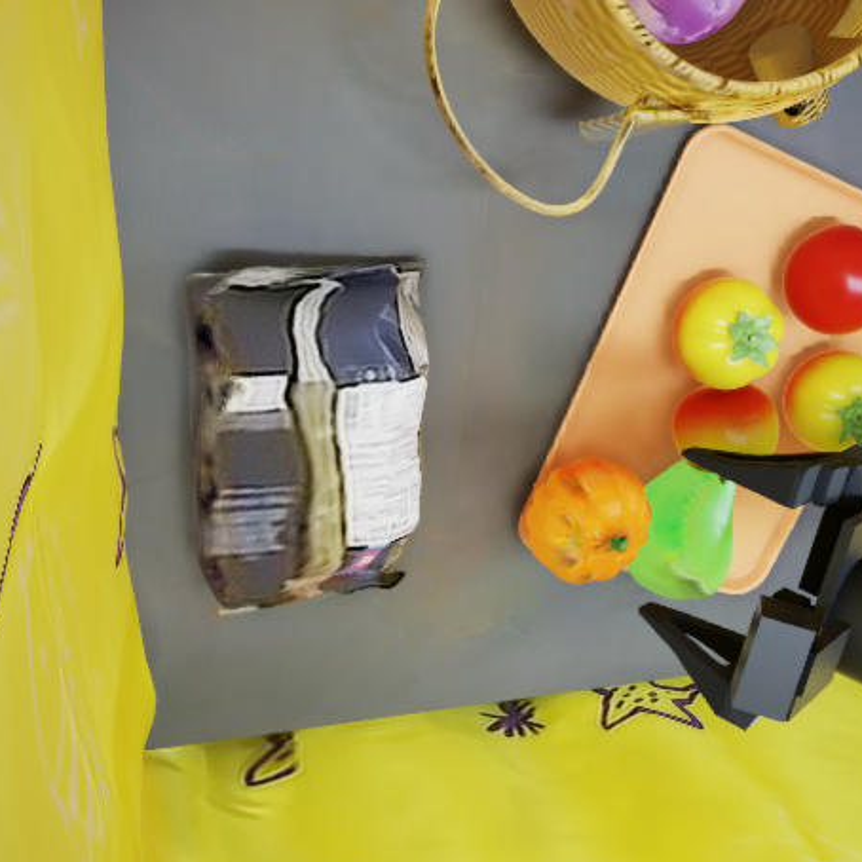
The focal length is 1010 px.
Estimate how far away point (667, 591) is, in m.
0.700
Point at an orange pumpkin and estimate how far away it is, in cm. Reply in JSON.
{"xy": [599, 524], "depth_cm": 63.9}
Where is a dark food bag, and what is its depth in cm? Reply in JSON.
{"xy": [302, 380], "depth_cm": 54.9}
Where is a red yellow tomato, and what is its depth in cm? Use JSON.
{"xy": [836, 384], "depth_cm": 68.1}
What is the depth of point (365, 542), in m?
0.598
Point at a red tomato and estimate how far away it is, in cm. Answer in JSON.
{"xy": [838, 259], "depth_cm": 63.8}
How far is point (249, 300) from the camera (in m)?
0.538
